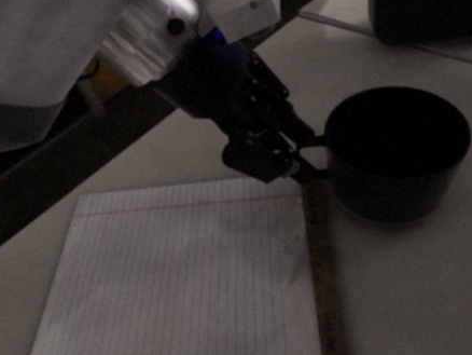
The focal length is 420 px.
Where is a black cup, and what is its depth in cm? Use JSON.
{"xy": [403, 172], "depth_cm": 46.1}
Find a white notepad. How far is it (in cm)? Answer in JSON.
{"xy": [197, 246], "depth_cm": 44.7}
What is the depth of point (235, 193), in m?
0.484
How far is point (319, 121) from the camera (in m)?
0.543
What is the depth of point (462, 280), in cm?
37.4
